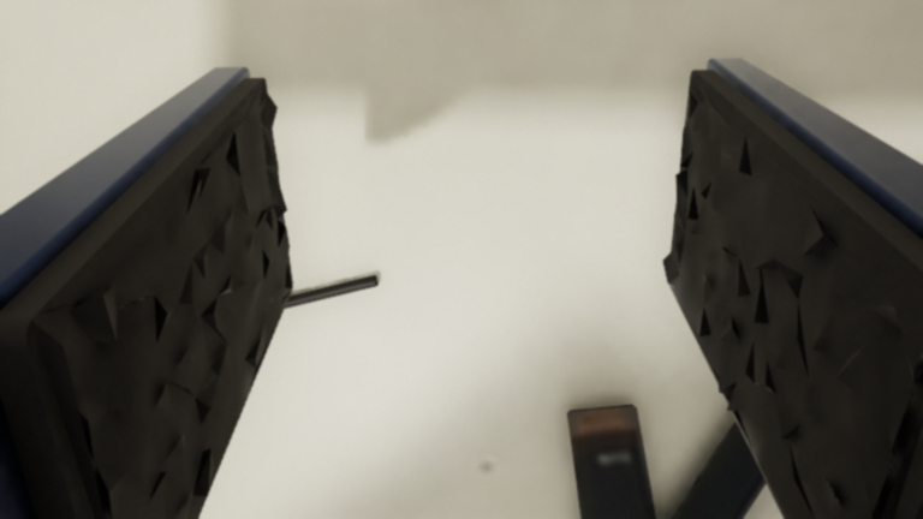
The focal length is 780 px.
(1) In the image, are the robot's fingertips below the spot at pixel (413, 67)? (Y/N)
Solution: Y.
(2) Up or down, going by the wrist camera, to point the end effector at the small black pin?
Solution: Move the hand down.
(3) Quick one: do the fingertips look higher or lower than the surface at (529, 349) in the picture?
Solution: In the picture, the fingertips appear higher than the surface at (529, 349).
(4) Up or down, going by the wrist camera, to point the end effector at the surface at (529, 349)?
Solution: Move the hand down.
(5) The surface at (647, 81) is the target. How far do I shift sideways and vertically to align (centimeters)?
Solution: Shift 2.7 cm right and 0.2 cm up.
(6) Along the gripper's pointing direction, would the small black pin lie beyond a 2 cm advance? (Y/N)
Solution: Y
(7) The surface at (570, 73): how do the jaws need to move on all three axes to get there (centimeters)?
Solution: About 1.5 cm right, 0.3 cm up and 4.0 cm forward.
